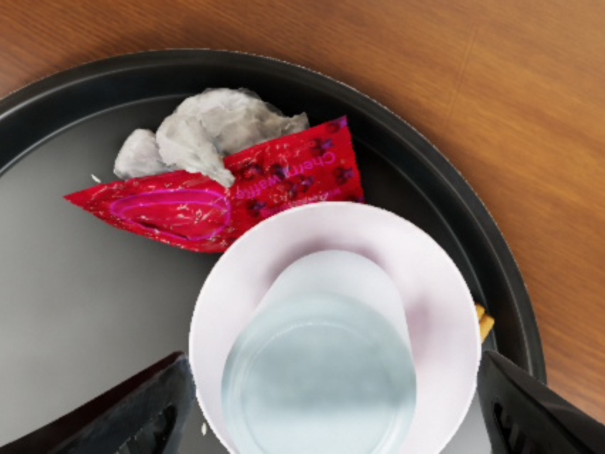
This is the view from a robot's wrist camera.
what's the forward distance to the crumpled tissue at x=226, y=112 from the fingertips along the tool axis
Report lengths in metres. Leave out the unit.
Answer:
0.100
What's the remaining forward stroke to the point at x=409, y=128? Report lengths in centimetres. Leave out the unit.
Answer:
9.9
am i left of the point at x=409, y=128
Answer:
Yes
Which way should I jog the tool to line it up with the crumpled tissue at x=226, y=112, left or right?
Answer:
left
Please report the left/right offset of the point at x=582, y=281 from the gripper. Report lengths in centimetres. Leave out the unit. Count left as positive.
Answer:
-13.7
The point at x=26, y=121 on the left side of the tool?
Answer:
Yes
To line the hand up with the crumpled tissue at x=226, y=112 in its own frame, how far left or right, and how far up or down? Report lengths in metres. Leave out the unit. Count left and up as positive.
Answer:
0.058, 0.066
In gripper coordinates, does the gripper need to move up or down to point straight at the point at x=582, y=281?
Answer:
down
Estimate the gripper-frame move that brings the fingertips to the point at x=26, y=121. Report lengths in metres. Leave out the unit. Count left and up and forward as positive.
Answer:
0.167, 0.061, 0.108
